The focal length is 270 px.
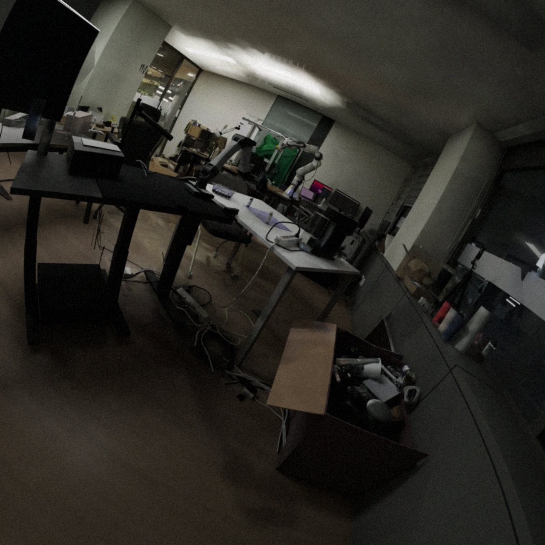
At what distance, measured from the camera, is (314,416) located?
0.92m

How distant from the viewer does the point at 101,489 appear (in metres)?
0.58

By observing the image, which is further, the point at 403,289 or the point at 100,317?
the point at 403,289

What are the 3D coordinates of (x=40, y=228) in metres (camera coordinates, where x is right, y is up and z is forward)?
(-1.871, 0.355, 1.568)

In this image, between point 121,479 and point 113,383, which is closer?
point 121,479

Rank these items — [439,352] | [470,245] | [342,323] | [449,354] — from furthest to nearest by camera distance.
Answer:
[342,323] → [470,245] → [439,352] → [449,354]

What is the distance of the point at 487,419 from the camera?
659mm

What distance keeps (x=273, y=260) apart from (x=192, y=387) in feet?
8.01

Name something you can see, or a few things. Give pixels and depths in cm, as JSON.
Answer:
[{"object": "black box", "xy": [99, 162], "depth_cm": 93.9}, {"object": "black appliance", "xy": [348, 223], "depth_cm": 160.2}, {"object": "big carton", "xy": [329, 439], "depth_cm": 84.5}, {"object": "black chair", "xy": [232, 230], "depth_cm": 222.5}]

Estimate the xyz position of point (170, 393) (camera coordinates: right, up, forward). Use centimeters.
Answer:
(-49.3, -58.6, 114.8)

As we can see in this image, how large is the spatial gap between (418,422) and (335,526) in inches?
24.99

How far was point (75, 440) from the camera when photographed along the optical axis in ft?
2.24

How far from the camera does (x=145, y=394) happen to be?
106.5 cm

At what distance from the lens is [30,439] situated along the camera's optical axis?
560mm

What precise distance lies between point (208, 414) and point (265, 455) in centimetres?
34.1

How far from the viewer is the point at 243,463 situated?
0.98 m

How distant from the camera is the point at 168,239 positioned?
257.4cm

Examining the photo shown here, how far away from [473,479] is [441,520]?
18.4cm
